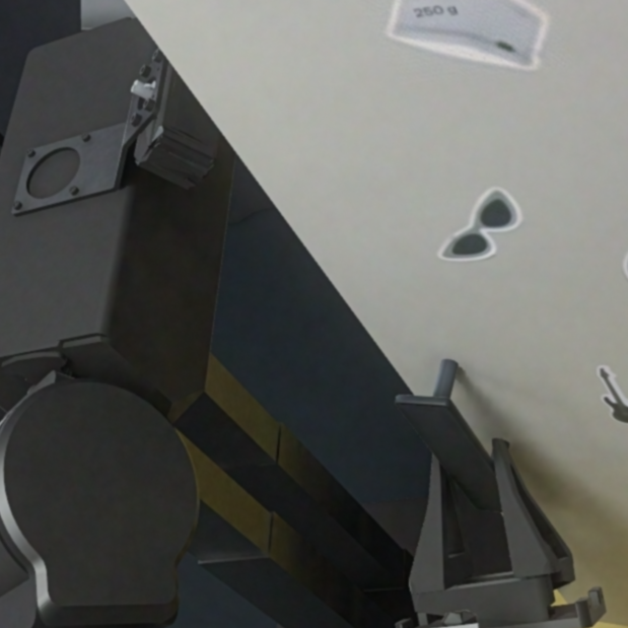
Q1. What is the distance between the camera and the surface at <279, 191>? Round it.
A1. 50 centimeters.

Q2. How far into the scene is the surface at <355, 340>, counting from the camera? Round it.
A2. 232 centimeters.

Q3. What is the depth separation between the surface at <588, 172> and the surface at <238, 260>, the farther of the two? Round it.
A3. 215 centimeters.

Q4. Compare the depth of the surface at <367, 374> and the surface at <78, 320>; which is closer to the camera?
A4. The surface at <78, 320>.

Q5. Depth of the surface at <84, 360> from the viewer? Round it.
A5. 63 centimeters.

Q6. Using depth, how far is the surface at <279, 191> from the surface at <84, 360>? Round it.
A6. 19 centimeters.

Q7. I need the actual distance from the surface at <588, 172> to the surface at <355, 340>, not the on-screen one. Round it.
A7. 190 centimeters.

